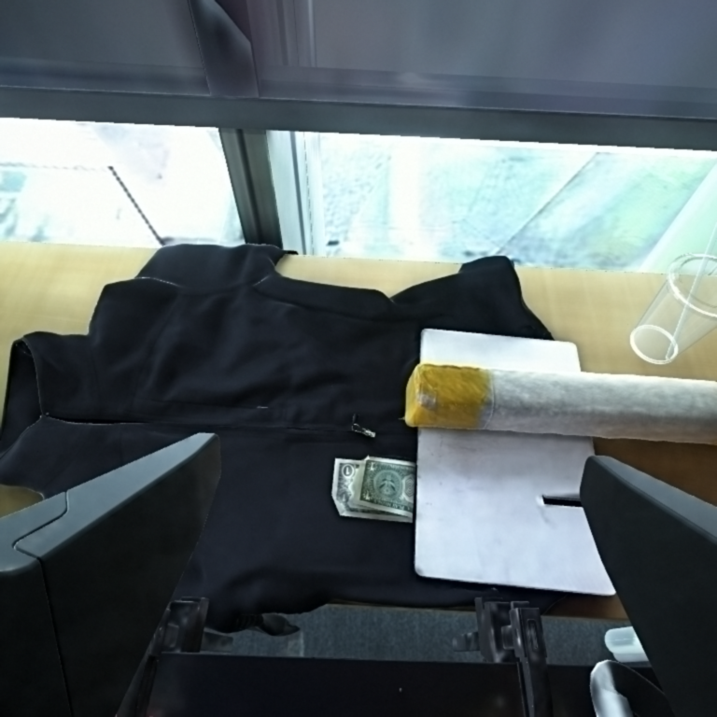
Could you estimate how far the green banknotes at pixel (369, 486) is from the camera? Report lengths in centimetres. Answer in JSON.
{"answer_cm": 53.1}

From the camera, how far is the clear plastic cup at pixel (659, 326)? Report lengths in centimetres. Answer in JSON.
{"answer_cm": 60.5}

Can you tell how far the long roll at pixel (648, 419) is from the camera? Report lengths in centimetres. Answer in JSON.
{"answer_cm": 53.4}

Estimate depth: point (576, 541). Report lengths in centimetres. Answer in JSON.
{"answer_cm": 51.3}

